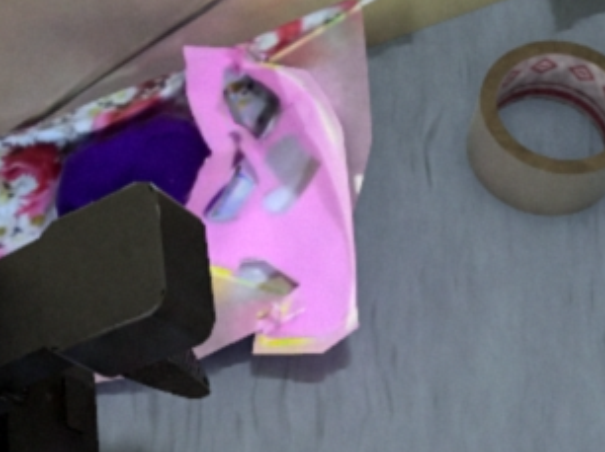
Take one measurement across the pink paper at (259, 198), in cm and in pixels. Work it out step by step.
Real size ~ 8.7 cm
Edge pixels: (188, 201), (349, 196)
Apparent size = sqrt((349 - 188)**2 + (201 - 196)**2) = 161 px
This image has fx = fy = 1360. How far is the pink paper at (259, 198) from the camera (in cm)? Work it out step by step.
Depth = focal length * real size / apparent size = 1360 * 8.7 / 161 = 73.5 cm
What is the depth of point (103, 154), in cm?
72.1
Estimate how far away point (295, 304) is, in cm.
72.7
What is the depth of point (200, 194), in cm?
73.2
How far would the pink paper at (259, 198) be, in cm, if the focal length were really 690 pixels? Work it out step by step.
Depth = focal length * real size / apparent size = 690 * 8.7 / 161 = 37.3 cm
